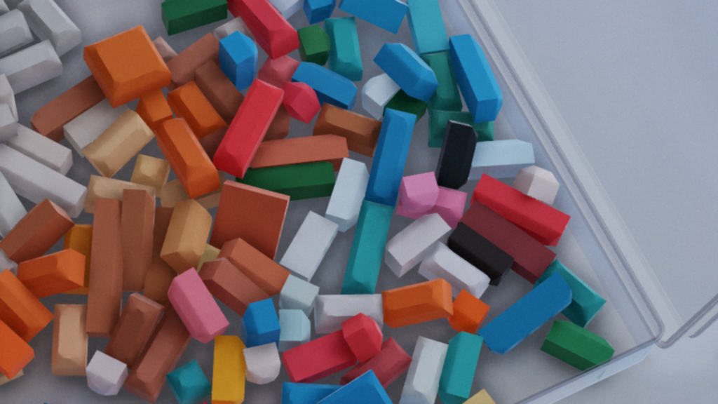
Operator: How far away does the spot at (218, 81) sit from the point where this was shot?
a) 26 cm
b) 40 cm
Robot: b)
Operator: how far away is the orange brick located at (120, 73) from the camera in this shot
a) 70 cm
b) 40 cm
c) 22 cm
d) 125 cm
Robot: b)
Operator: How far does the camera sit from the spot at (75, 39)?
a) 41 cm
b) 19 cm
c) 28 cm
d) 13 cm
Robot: a)
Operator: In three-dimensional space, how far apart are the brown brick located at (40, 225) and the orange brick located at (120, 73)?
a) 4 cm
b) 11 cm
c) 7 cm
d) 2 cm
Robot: a)
